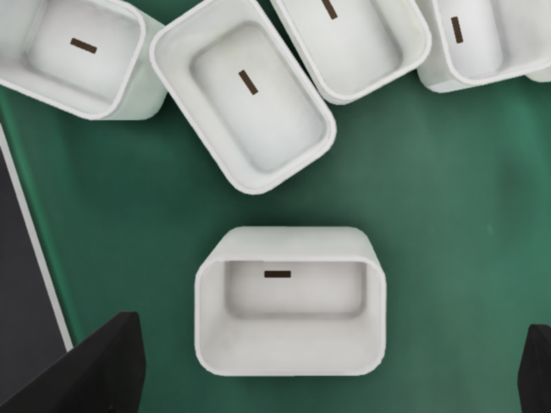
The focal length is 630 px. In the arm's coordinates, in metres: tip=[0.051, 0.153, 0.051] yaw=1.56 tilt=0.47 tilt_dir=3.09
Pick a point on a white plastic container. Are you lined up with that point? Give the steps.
White plastic container: at (241, 305)
Where the gripper would land: (325, 247)
Gap right in the picture ≈ -0.025 m
Gap up in the picture ≈ -0.018 m
Picture right, in the arm's axes = (cos(yaw), sin(yaw)) = (cos(1.56), sin(1.56)) = (0.011, 1.000)
Picture up, in the arm's axes = (-sin(yaw), cos(yaw)) = (-1.000, 0.011)
Move = gap right × picture right + gap up × picture up = -0.025 × (0.011, 1.000) + (-0.018) × (-1.000, 0.011) = (0.018, -0.025) m
New position = tip + move = (0.051, 0.153) + (0.018, -0.025) = (0.069, 0.128) m
Length of the move = √(0.018² + (-0.025)²) = 0.031 m
Lined up (within 0.02 m)? 0.031 ≥ 0.02, so no
